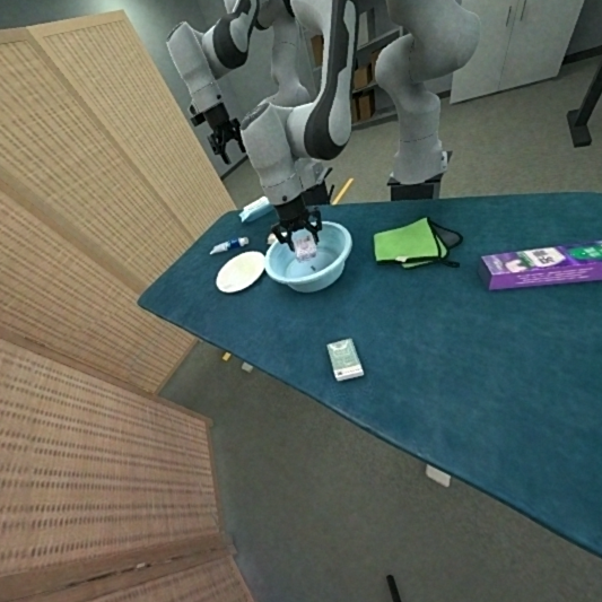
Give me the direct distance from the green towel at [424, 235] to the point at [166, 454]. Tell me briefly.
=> ~1.183 m
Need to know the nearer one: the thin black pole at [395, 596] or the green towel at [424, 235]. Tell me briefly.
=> I'd say the green towel.
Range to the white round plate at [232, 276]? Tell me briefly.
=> 0.799 m, roughly.
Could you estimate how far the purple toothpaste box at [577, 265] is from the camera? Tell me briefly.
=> Depth: 0.445 m.
